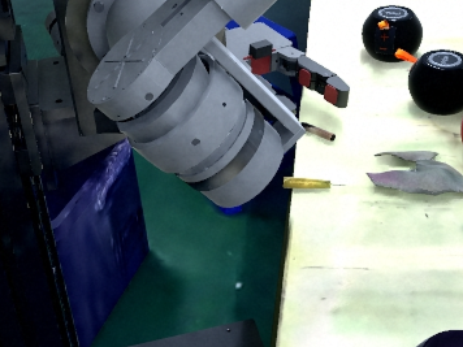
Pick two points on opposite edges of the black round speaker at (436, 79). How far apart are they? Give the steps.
Physical size: about 13.1 cm
Edges: (436, 49), (436, 115)
Size in the image = 115 - 49 = 66 px
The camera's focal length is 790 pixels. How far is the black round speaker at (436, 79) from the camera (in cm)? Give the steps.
Distance from the camera = focal length * physical size / size in the image = 790 * 13.1 / 66 = 156.8 cm
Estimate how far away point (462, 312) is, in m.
1.04
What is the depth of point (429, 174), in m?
1.27
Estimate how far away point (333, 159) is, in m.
1.38
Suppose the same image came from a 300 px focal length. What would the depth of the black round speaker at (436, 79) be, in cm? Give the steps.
Distance from the camera = focal length * physical size / size in the image = 300 * 13.1 / 66 = 59.5 cm
